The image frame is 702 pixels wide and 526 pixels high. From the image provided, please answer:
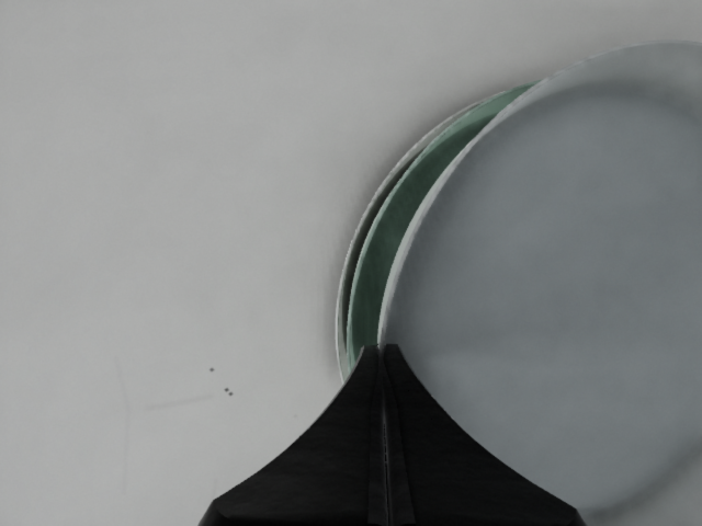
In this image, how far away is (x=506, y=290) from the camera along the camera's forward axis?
0.447 ft

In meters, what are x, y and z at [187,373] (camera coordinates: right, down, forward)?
(-0.065, 0.044, 0.159)

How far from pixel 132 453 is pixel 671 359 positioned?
0.723 feet

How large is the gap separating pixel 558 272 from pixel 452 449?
99 mm

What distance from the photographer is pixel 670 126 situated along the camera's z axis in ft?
0.461

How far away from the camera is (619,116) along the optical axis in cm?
13.5

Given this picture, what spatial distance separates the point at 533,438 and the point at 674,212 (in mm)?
99

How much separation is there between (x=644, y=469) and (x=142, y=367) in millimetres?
211

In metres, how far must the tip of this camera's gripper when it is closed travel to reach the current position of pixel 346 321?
0.059

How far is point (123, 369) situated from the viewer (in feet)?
0.501

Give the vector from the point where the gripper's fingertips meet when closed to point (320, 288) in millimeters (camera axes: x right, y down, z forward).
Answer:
(-21, -23, 54)

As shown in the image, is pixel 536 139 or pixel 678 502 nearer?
pixel 536 139

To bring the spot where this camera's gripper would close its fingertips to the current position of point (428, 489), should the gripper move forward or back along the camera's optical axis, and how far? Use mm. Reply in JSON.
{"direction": "back", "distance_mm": 61}

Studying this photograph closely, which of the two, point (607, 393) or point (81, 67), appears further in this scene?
point (607, 393)

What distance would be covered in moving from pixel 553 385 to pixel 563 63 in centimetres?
13.9

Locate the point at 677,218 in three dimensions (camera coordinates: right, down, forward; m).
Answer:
(0.122, -0.017, 0.149)

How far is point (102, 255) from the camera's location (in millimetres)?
144

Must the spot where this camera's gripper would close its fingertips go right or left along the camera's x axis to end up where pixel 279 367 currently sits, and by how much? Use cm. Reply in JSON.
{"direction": "left", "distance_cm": 3.9}

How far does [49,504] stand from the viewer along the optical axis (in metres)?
0.155

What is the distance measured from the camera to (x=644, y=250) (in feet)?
0.485

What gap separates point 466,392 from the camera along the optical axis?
14.0 centimetres

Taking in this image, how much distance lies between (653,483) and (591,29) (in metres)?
0.201

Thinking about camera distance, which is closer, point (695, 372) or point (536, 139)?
point (536, 139)

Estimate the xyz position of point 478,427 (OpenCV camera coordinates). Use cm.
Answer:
(4.6, 6.0, 14.4)

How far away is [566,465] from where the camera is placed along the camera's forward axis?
0.158m
